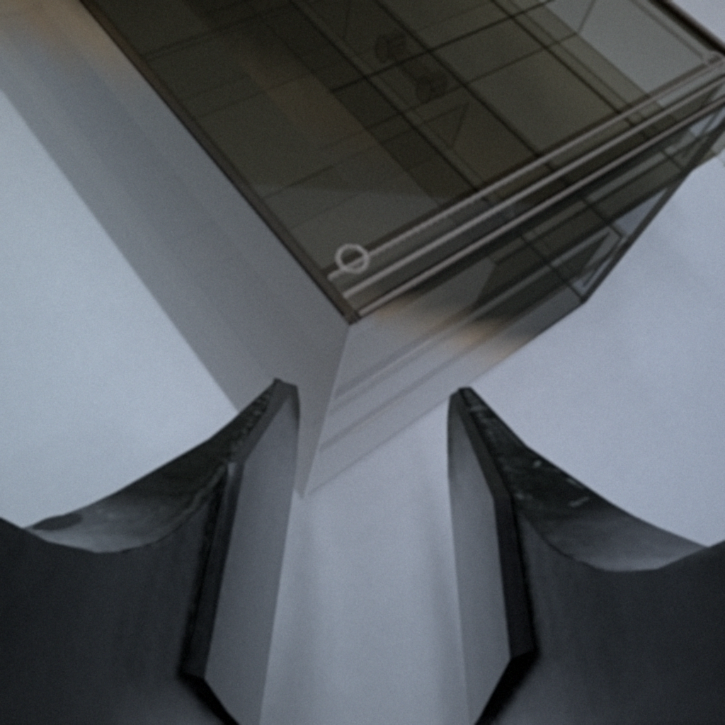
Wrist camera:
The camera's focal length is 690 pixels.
Is the surface at (8, 379) leftwards compared to the claw? Return a boolean.
true
Which direction, left or right, aligns the end effector with the surface at (642, 414)? Answer in a sentence.
With the gripper as reference, the surface at (642, 414) sits to the right.
Question for the scene: gripper goes 7 centimetres ahead in its facing direction — is the surface at (664, 467) still beyond it? Return a boolean.
false
Along the gripper's forward direction, how far do the fingertips have left to the surface at (8, 379), in centimeters? Answer in a sentence.
Measured along the approach axis, the fingertips are short of the surface at (8, 379) by 3.6 centimetres.
